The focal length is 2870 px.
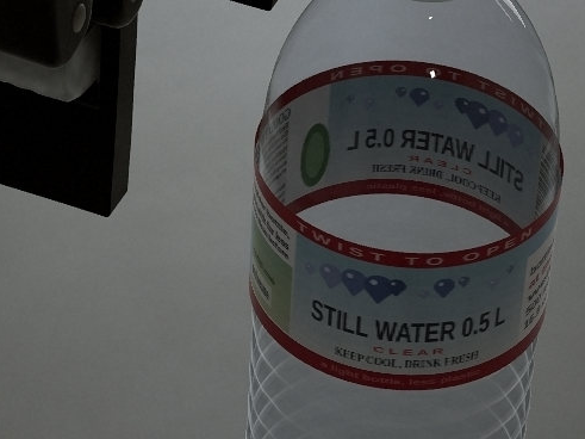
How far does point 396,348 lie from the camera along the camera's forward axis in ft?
1.926

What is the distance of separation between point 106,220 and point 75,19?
1.299 feet

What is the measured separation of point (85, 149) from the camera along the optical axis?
432 millimetres

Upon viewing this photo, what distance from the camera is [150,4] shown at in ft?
2.835

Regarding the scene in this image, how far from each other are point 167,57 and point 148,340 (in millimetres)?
124

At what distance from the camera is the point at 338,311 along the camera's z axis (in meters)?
0.585

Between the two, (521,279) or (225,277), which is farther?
(225,277)

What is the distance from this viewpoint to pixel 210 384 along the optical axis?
0.737 m

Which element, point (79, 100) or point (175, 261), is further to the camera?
point (175, 261)

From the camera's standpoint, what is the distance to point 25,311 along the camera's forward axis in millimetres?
754

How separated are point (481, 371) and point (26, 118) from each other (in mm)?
188

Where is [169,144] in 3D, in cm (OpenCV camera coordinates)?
(-3.5, -2.1, 81.2)

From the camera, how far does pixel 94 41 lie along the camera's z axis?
1.364ft

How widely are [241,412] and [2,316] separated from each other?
71 millimetres

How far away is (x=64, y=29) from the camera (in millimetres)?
388

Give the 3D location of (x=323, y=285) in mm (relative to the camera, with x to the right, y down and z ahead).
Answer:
(6, 13, 583)

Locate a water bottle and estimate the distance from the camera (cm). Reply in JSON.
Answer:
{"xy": [454, 184], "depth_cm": 56.5}

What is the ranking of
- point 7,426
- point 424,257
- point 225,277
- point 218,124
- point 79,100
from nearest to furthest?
point 79,100
point 424,257
point 7,426
point 225,277
point 218,124
